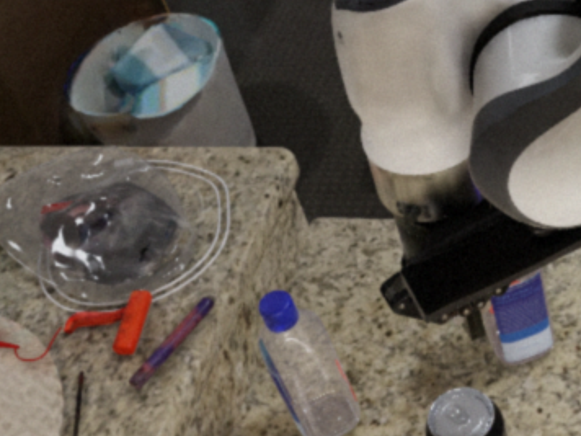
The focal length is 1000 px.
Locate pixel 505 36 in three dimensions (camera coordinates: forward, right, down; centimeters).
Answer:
(57.8, 12.6, -10.6)

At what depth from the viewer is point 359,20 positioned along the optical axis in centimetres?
58.4

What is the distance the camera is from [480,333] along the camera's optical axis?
82.6 centimetres

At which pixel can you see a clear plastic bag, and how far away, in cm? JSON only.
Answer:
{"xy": [49, 227], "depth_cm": 109.3}

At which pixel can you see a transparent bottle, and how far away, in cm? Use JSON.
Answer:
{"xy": [319, 400], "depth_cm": 92.4}

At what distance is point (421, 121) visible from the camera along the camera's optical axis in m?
0.62

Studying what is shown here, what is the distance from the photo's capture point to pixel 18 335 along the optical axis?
1.03 meters

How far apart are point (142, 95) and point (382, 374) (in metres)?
1.66

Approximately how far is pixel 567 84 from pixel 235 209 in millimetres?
604

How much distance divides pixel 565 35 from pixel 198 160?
650 mm

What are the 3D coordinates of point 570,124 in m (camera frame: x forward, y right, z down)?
(0.514, 0.147, -0.049)

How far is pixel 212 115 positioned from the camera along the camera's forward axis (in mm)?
2612

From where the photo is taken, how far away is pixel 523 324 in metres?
0.92

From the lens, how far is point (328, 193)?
262.5cm

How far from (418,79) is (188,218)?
52.9 cm

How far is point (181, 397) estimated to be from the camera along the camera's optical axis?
92.4 centimetres
